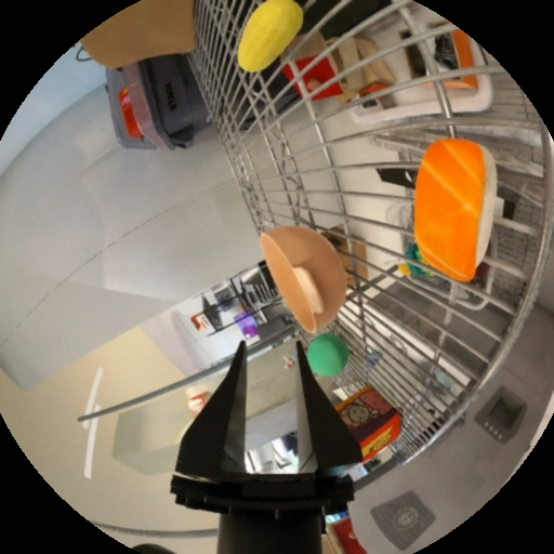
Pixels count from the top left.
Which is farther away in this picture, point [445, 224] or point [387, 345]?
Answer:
point [387, 345]
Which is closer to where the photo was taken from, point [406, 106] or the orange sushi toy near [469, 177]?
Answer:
orange sushi toy near [469, 177]
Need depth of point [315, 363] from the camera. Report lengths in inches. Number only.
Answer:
11.1
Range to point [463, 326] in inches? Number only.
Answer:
18.8
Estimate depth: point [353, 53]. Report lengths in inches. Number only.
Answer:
9.7
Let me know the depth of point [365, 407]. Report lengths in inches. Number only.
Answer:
9.4
